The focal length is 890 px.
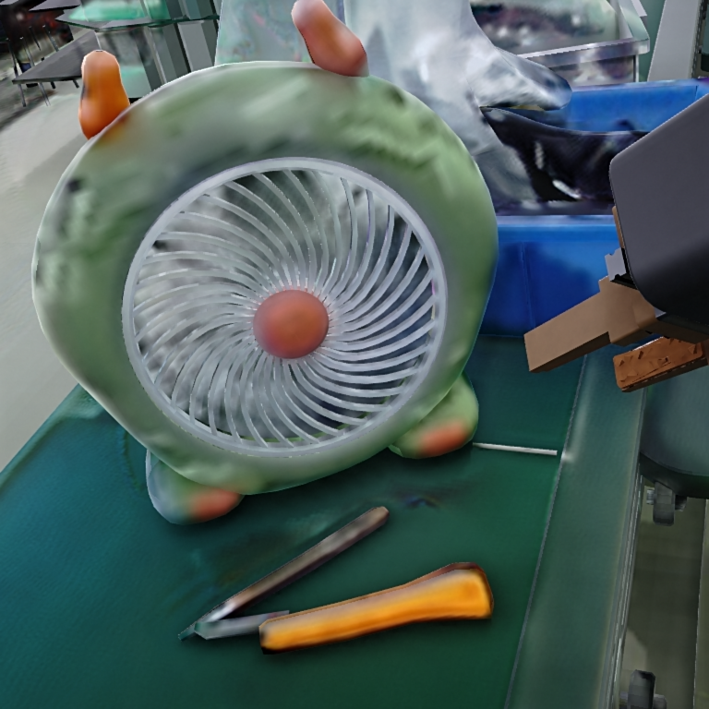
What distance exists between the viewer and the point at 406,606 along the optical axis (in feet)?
1.613

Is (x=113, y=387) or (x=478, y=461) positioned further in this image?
(x=478, y=461)

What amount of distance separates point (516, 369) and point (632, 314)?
15.99 inches

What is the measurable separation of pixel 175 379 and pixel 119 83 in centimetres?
17.6

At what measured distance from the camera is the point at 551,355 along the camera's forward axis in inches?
11.30

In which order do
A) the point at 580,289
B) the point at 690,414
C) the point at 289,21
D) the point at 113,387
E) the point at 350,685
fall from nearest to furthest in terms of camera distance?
the point at 350,685
the point at 113,387
the point at 690,414
the point at 580,289
the point at 289,21

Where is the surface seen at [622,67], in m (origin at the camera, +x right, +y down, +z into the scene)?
(0.267, -0.286, 0.886)

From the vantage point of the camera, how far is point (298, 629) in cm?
49.3

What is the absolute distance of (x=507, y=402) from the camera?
0.637 m

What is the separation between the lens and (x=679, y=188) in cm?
20.5

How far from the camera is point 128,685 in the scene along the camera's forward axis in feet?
1.649

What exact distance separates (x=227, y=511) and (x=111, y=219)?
210mm

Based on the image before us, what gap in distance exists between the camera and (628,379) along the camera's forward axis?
319 mm

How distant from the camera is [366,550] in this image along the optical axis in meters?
0.550

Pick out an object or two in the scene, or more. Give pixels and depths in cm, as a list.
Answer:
- orange utility knife (396, 609): 49.1 cm
- green desk fan (298, 200): 50.9 cm

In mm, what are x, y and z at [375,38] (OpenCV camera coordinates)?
(15, -235, 660)

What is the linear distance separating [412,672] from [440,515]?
112 mm

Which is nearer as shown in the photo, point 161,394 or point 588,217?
point 161,394
